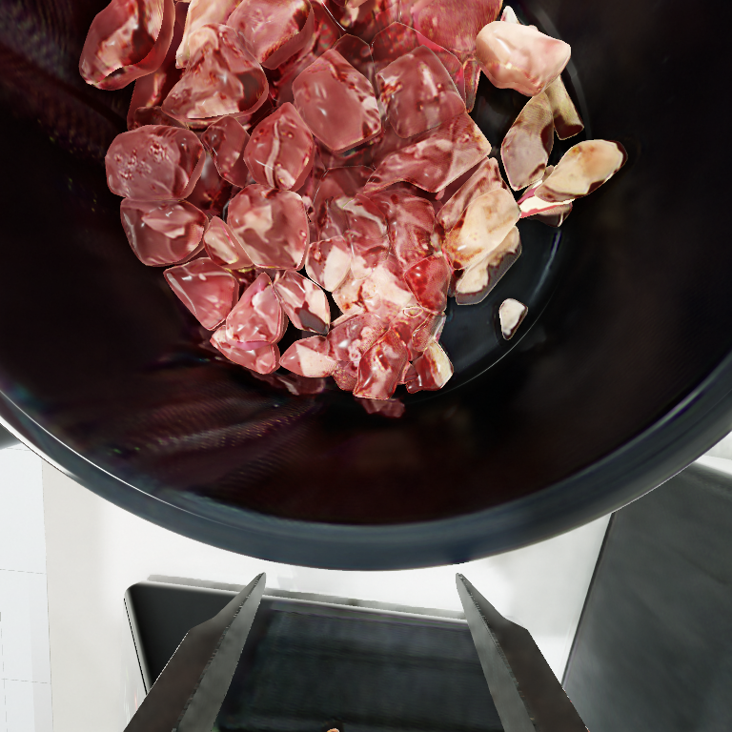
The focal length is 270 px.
Which way should I jog the tool to line it up with the red meat chunk at (x=145, y=42), left or right? left
The surface at (x=280, y=645): left or right of the hand? left
How much farther forward along the tool axis is the red meat chunk at (x=145, y=42) than the fingertips, in m? 0.011
